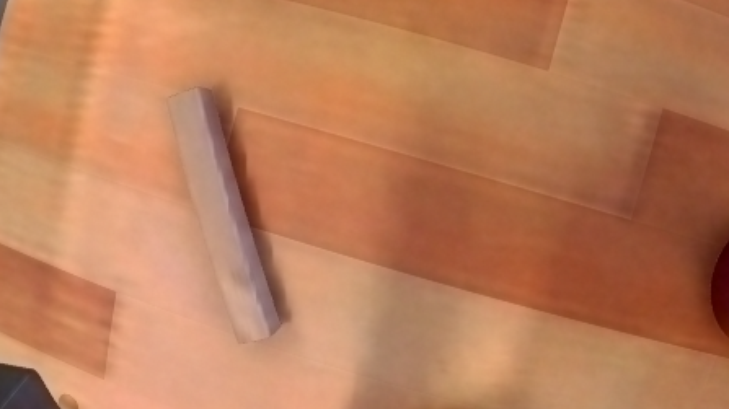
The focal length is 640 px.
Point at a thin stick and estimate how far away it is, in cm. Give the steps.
Pixel: (214, 191)
Edges: (185, 91), (258, 340)
Span in pixels = √((258 - 185)² + (340 - 91)²) = 259 px
Physical span ≈ 6.6 cm
Distance = focal length · physical span / span in pixels = 640 · 6.6 / 259 = 16.3 cm
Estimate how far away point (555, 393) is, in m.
0.166
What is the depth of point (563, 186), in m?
0.162
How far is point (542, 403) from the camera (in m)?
0.167
